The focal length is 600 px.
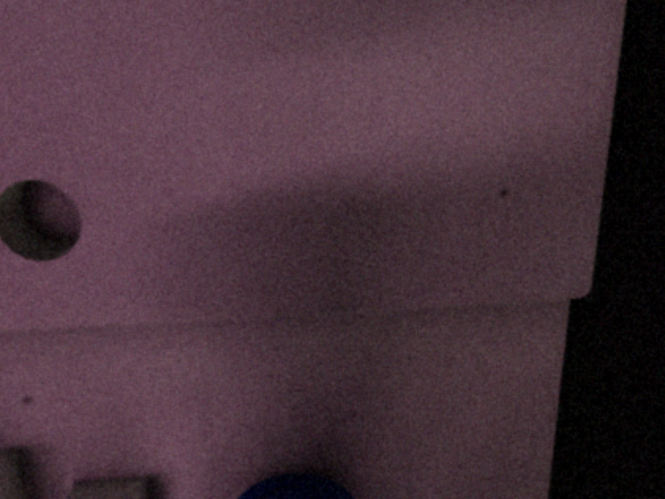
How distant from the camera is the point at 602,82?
12.4 centimetres

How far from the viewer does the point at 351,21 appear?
0.115 meters

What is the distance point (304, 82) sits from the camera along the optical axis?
0.117 meters

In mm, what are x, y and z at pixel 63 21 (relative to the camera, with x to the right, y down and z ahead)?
(-50, -42, 110)

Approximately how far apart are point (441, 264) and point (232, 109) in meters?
0.055

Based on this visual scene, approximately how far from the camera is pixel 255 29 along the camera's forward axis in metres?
0.113

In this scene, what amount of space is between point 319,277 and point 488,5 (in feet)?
0.207

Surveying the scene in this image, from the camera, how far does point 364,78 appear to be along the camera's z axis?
11.8cm

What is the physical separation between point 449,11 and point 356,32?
0.060 feet

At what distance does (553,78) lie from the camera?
122mm

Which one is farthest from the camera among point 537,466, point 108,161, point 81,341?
point 537,466

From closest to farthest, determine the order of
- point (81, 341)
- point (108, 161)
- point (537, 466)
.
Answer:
point (108, 161) → point (81, 341) → point (537, 466)

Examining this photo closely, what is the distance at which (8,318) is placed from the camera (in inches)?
4.93

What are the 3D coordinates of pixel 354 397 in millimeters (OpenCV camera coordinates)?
(6, 38, 155)

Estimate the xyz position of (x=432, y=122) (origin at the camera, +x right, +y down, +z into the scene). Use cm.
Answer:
(2.0, -2.5, 12.2)

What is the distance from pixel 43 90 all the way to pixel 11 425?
3.40 inches

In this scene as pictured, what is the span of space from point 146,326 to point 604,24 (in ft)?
0.388

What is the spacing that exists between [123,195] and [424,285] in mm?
66

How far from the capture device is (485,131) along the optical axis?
0.407 ft

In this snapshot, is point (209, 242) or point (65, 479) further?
point (65, 479)

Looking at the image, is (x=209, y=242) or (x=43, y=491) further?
(x=43, y=491)

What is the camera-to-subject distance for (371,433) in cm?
15.9

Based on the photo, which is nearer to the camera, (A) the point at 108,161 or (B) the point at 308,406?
(A) the point at 108,161
